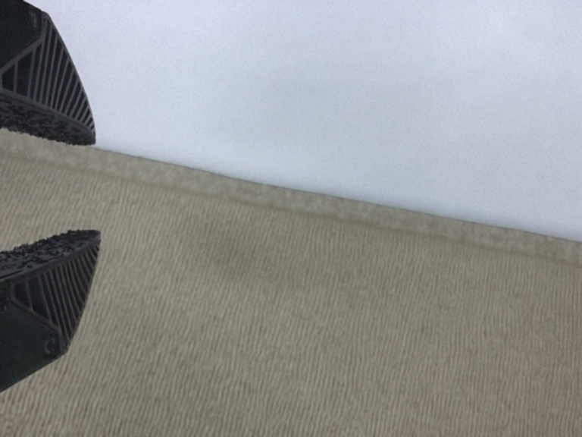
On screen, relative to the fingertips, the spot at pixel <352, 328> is lower.
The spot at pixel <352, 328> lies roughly 12.8 centimeters from the fingertips.
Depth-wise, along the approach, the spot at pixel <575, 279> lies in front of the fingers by 8.8 centimeters.
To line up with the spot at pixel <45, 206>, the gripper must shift left.
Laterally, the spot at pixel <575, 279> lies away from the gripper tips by 20.2 centimeters right.
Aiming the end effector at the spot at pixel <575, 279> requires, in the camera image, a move down.
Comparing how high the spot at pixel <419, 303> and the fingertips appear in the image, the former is lower.
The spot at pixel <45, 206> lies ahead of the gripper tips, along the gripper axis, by 4.5 centimeters.
